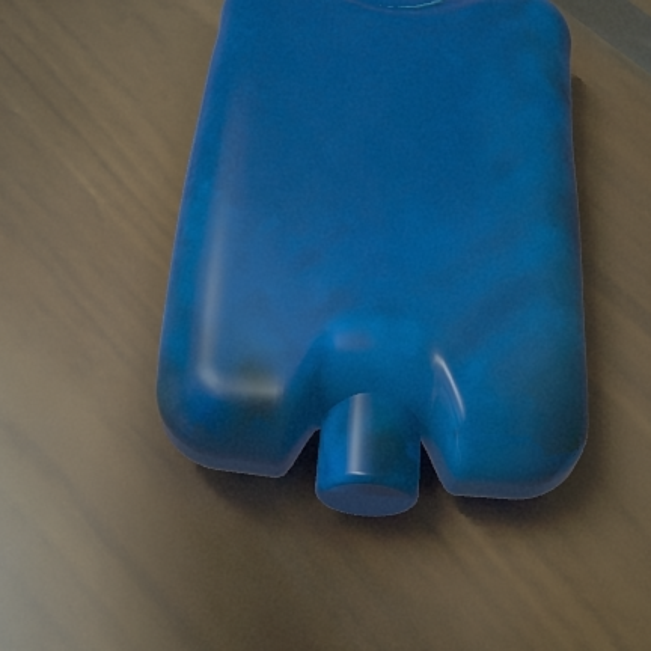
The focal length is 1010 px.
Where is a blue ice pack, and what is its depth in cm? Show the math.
Location: (314, 184)
Edges: (171, 258), (581, 258)
Apparent size = 581 - 171 = 410 px
True size ≈ 8.6 cm
Distance from the camera = focal length · true size / apparent size = 1010 · 8.6 / 410 = 21.2 cm
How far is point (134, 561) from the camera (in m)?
0.20
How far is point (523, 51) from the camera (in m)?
0.24
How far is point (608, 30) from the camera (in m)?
0.28
